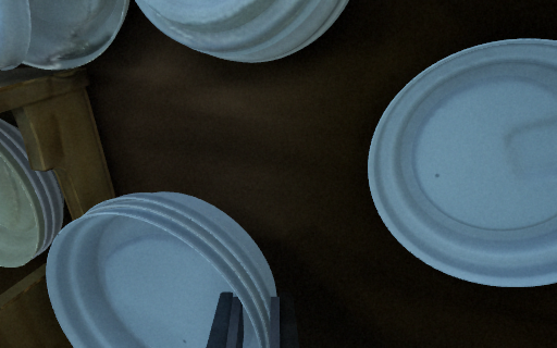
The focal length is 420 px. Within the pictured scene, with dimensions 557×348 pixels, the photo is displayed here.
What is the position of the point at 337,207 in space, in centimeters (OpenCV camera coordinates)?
(2.4, 1.4, 17.4)

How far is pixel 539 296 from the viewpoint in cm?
15.8

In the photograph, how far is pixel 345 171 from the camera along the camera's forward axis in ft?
0.55

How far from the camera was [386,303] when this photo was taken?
0.608 ft

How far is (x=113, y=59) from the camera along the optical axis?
18.5 centimetres

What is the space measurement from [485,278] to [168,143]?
140 millimetres

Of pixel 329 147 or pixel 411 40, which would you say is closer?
pixel 411 40

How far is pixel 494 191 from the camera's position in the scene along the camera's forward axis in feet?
0.48

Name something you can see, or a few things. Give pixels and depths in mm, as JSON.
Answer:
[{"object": "white lid", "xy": [182, 220], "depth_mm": 136}]

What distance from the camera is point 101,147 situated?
0.21 metres

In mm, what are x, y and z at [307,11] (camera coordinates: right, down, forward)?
(8, -48, 125)

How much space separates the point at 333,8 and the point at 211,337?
0.11 m

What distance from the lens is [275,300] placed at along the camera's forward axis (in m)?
0.14

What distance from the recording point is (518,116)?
13.3cm

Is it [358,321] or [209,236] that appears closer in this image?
[209,236]

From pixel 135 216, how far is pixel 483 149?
11.5cm

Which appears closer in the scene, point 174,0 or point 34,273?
point 174,0

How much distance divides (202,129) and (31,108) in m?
0.07
